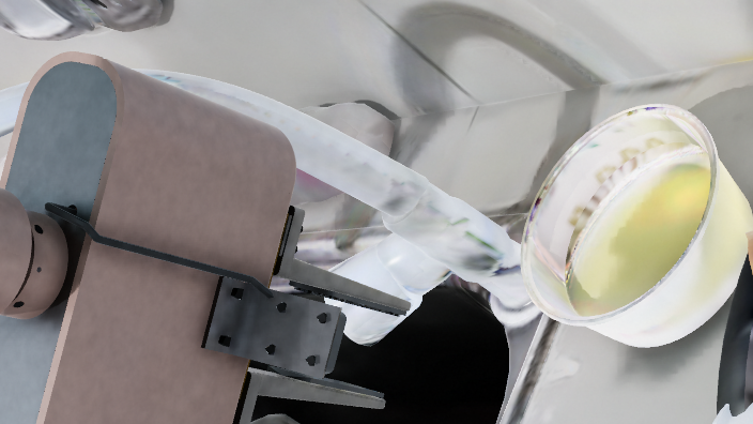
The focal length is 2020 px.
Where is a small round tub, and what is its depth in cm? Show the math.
Position in the image: (635, 191)
Opposite edges: (604, 334), (680, 107)
Apparent size = sqrt((680 - 604)^2 + (334 - 107)^2) = 239 px
True size ≈ 11.2 cm
Distance from the camera = focal length * true size / apparent size = 2020 * 11.2 / 239 = 94.7 cm
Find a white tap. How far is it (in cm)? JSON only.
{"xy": [431, 229], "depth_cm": 98.3}
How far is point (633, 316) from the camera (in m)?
0.900
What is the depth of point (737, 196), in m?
0.917
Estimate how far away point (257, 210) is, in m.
0.747
